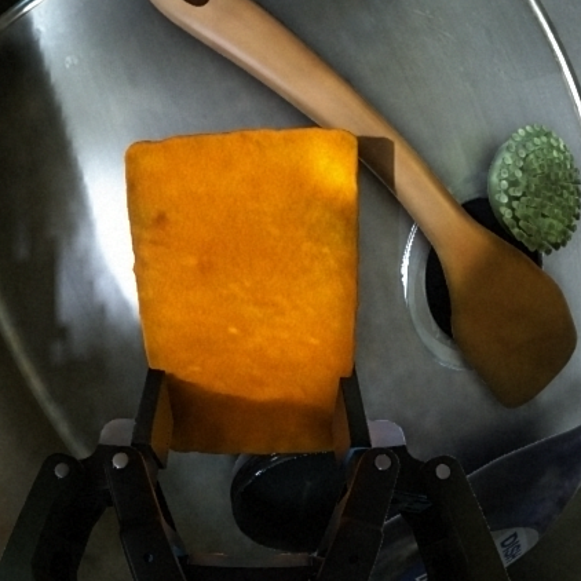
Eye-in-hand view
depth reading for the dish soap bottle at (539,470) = 16.1cm
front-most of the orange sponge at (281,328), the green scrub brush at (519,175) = the orange sponge
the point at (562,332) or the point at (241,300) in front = the point at (241,300)
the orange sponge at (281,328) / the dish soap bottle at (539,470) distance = 20.2cm
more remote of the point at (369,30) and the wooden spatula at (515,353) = the wooden spatula at (515,353)
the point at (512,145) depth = 13.2cm
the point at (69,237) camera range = 14.7cm
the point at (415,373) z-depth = 18.4cm
